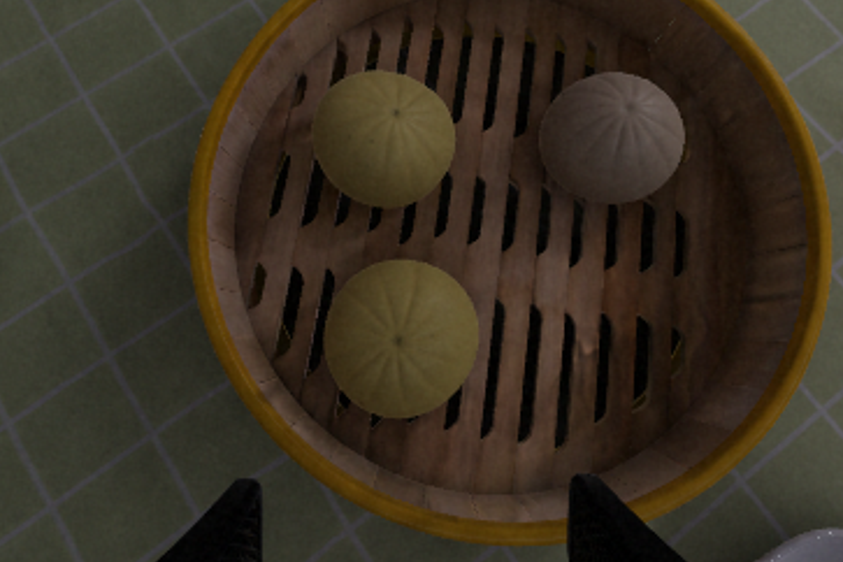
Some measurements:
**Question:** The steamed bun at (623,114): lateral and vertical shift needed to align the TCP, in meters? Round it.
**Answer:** 0.07 m right / 0.09 m up.

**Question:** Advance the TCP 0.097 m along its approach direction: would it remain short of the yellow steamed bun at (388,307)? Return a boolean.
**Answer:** False

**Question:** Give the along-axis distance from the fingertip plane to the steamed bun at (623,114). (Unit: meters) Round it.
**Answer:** 0.08 m.

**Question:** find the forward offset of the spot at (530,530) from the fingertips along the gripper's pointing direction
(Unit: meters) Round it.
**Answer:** 0.03 m.

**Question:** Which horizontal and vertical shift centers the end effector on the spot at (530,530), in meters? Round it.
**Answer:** 0.03 m right / 0.03 m down.

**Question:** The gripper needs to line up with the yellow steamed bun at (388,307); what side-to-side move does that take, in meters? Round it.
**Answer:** 0.01 m left.

